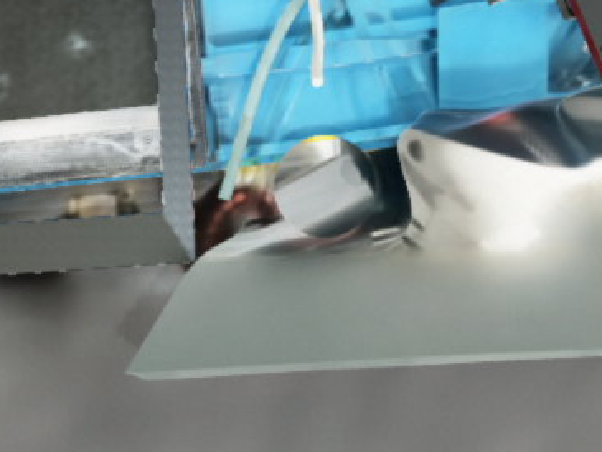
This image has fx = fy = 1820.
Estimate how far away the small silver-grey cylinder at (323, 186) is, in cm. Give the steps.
Real span ≈ 4.2 cm
Edges: (288, 222), (361, 150)
Apparent span = √((361 − 288)² + (222 − 150)²) = 103 px
Depth = focal length × real span / apparent span = 1820 × 4.2 / 103 = 74.2 cm
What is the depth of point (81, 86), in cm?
76.0
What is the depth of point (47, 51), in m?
0.762
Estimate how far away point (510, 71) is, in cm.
76.8
